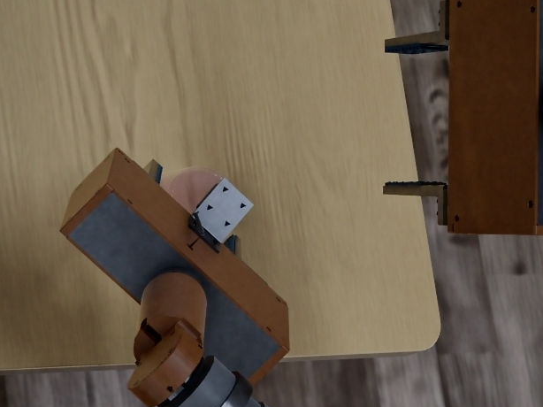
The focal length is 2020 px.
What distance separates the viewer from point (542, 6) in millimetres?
1235

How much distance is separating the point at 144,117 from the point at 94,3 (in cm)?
9.4

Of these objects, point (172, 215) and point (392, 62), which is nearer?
point (172, 215)

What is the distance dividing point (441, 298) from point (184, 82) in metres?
1.07

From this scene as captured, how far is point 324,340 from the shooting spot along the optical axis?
60.93 inches

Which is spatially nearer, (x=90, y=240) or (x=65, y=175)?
(x=90, y=240)

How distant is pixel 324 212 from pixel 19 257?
0.27 metres

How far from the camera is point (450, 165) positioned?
1.30 metres

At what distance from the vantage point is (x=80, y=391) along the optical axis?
224.8cm

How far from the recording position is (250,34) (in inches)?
62.53

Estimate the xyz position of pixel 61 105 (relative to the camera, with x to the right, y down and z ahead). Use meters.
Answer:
(-0.154, -0.072, 1.480)

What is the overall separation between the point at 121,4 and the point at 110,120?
0.10 meters

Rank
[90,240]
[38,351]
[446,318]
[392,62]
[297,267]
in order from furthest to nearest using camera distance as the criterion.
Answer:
1. [446,318]
2. [392,62]
3. [297,267]
4. [38,351]
5. [90,240]

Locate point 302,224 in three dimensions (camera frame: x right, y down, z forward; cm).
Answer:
(2.4, 1.6, 156.6)

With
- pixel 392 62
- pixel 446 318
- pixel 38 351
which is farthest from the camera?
pixel 446 318

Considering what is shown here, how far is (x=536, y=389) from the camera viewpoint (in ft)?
8.51

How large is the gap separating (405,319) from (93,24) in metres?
0.34

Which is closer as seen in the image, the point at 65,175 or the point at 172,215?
the point at 172,215

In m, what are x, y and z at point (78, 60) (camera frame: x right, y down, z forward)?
(-0.143, -0.106, 1.498)

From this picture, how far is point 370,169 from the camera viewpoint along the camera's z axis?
5.300 ft

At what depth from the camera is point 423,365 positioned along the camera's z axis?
8.232ft

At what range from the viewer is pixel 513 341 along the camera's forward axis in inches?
102.19

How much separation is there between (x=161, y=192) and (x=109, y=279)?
6.47 inches
